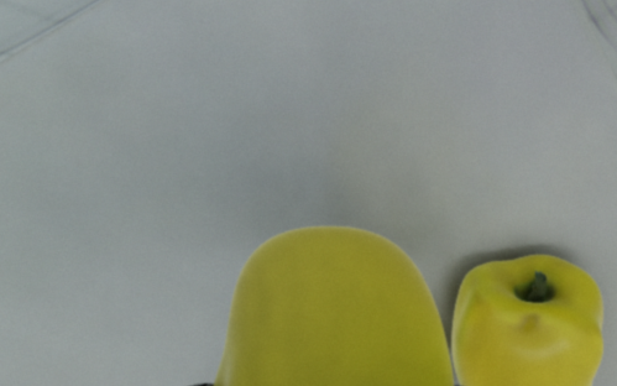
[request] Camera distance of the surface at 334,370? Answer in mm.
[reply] around 154 mm
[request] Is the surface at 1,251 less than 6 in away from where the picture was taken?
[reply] no
